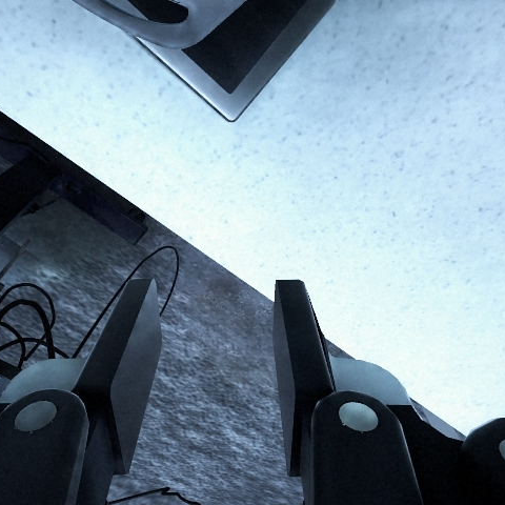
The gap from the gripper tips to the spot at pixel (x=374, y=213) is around 15.8 cm.
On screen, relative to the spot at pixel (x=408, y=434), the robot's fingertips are higher.
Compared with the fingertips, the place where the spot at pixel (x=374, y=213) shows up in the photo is higher.
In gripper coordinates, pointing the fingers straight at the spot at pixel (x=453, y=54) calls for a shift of 10.9 cm right and 6.2 cm up.
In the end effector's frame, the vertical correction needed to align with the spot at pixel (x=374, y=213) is 2.0 cm down.
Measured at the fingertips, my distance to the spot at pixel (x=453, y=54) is 17.8 cm.
